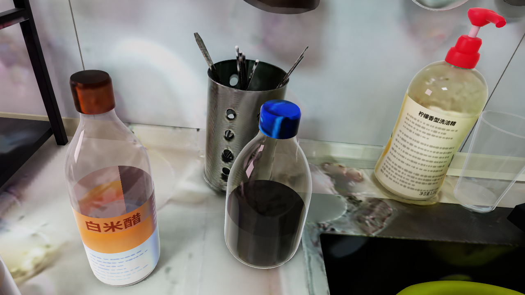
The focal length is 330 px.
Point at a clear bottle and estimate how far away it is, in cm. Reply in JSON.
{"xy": [270, 176], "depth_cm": 29.7}
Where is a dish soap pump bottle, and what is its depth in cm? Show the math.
Position in the image: (427, 122)
Endpoints: (399, 195), (460, 67)
Apparent size = sqrt((460 - 399)**2 + (195 - 67)**2) = 142 px
Actual size ~ 18.9 cm
Distance = focal length * actual size / apparent size = 330 * 18.9 / 142 = 43.9 cm
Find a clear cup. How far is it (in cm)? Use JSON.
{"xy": [502, 155], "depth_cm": 41.9}
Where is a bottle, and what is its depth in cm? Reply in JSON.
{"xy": [111, 166], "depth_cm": 25.0}
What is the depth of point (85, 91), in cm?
22.5
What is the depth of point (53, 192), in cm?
42.2
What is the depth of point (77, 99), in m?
0.229
